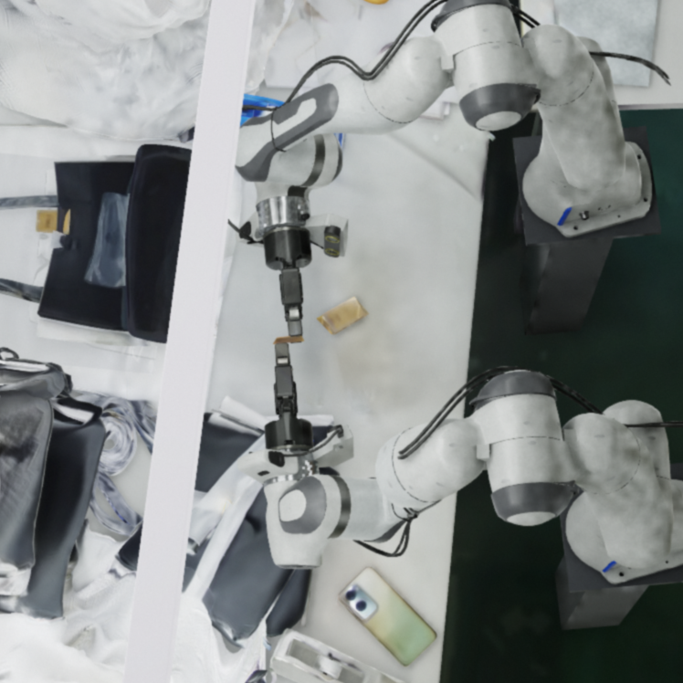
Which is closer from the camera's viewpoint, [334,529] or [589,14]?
[334,529]

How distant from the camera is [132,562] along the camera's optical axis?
3.533 metres

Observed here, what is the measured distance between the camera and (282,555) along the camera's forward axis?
130.67 inches

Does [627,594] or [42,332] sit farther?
[627,594]

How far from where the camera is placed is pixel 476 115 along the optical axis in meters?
3.154

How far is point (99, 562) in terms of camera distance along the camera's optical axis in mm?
3608

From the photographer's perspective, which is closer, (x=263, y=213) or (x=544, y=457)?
(x=544, y=457)

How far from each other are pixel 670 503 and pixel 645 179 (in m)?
0.742

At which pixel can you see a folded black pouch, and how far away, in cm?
(108, 212), 374.7 cm

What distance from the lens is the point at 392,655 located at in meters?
3.565

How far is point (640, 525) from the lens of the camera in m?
3.213

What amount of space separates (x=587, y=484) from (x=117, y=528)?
907 mm

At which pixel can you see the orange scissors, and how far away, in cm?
(375,1), 389.0 cm

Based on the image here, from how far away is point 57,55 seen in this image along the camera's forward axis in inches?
149.52

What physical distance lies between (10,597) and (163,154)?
0.827 m

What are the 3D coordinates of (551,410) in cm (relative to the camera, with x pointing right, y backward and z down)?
(29.3, -302.7, 9.6)

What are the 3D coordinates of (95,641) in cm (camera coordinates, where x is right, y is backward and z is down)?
(-39.7, -349.6, 48.4)

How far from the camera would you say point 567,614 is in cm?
416.3

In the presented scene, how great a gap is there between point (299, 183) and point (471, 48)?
0.419 meters
